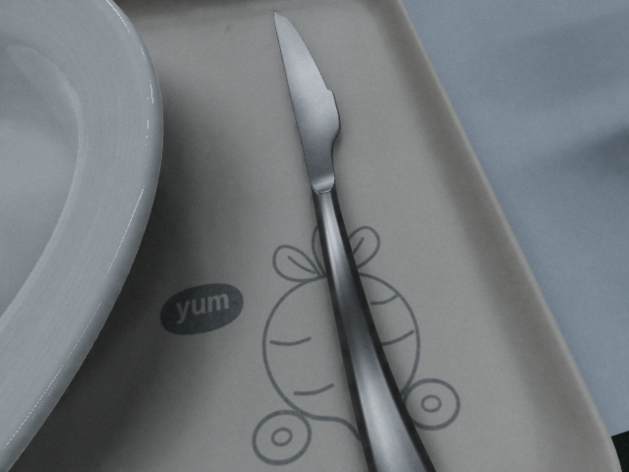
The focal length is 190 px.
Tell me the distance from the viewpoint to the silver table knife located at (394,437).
54 millimetres.
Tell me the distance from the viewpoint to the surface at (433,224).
78 millimetres.
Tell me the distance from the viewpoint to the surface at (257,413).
63 millimetres.
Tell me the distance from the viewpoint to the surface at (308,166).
81 millimetres.
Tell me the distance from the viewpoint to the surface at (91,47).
61 millimetres.
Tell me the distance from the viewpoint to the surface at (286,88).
98 millimetres.
